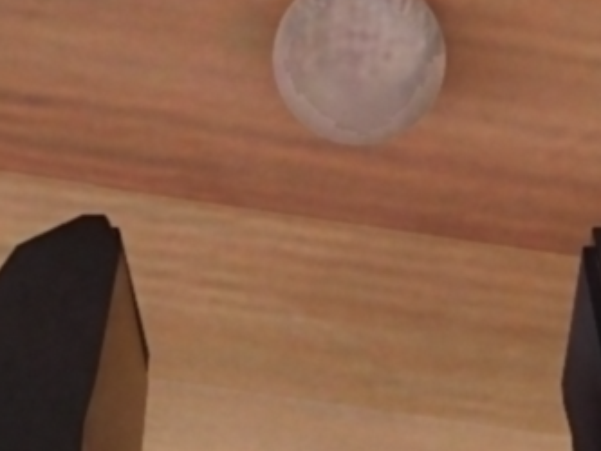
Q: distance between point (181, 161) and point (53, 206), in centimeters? 2.3 cm
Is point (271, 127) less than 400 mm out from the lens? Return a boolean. True
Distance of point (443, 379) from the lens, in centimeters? 19.3 cm
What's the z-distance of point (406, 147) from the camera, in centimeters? 18.6 cm
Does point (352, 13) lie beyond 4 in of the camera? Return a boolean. True
